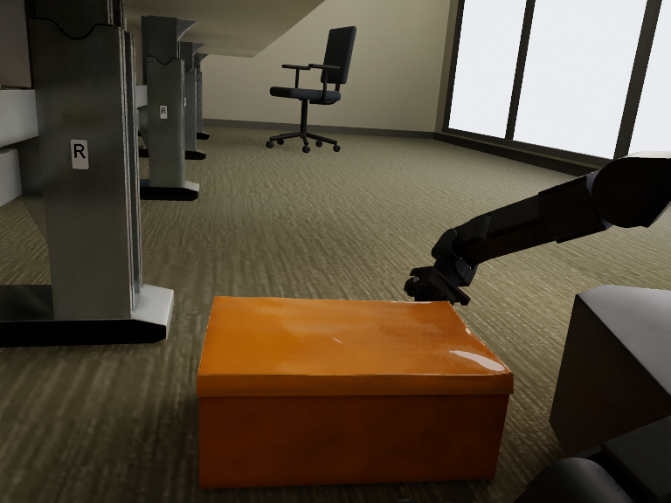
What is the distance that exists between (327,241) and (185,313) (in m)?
0.745

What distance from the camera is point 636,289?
0.807 metres

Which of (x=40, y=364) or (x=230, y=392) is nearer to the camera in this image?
(x=230, y=392)

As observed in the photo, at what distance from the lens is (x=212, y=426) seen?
2.177 feet

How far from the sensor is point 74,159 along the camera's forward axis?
3.039 feet

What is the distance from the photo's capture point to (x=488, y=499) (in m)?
0.708

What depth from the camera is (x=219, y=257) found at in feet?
5.281

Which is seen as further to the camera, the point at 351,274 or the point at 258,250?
the point at 258,250

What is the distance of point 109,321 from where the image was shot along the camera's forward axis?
102.6cm

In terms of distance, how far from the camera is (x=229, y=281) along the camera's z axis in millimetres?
1417

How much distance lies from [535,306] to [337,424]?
34.93 inches

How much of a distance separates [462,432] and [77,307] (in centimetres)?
72.2

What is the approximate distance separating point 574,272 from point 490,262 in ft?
0.857

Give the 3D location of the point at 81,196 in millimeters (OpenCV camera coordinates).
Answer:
(-445, -96, 947)

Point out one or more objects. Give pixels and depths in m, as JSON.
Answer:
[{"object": "orange box lid", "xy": [331, 339], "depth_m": 0.753}]

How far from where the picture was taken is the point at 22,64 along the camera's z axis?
1275mm

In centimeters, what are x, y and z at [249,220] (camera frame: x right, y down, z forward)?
(-33.0, -11.9, 207.2)

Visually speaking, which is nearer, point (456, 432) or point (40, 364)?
point (456, 432)
